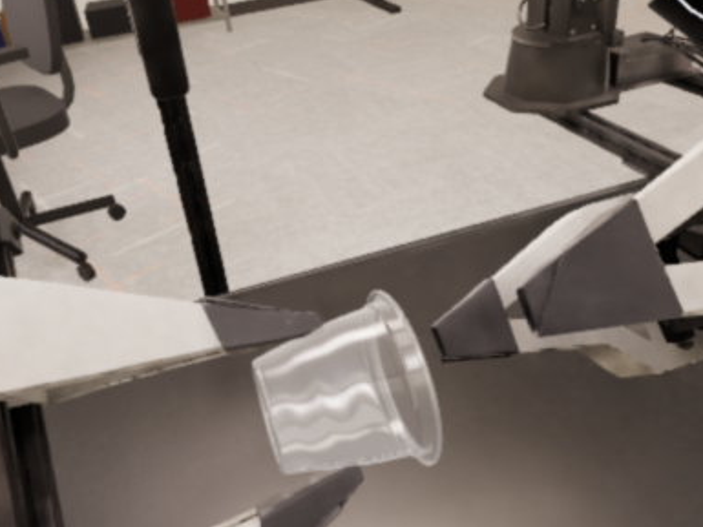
1. depth check: the surface at 384,289 beyond the clear plastic cup located at 329,391?
Yes
2. Work out how far the surface at 499,433 is from the camera's viewpoint. (in cm) Round it. Write numbers in words.
Thirty-nine centimetres
3. Need the closer of the surface at 137,352 and the surface at 594,376 to the camera.
The surface at 137,352
4. For this image, is the surface at 163,526 less than 61 centimetres away from the camera?
Yes
5. Which is nearer in depth, the surface at 22,283 or the surface at 41,422?
The surface at 22,283
6. Estimate, in the real 3D scene, the distance from the clear plastic cup located at 329,391 to the surface at 41,422. (in cm) Round it. Write numbers in words.
Eight centimetres
